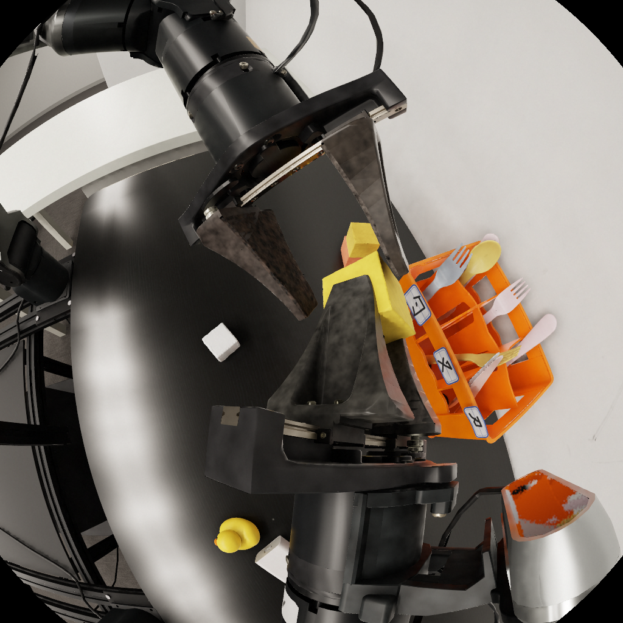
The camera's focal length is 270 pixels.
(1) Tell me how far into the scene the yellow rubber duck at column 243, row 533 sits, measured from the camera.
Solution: About 23.6 centimetres
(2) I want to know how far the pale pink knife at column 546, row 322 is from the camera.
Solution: About 22.1 centimetres
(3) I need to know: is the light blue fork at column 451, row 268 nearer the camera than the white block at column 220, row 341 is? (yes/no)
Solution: Yes
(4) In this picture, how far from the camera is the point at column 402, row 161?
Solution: About 38.7 centimetres
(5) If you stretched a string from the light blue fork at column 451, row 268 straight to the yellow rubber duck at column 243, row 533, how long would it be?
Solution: About 38.6 centimetres
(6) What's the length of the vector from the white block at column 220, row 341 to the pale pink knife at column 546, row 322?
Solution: About 38.0 centimetres
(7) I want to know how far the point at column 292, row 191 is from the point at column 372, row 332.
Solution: About 41.1 centimetres
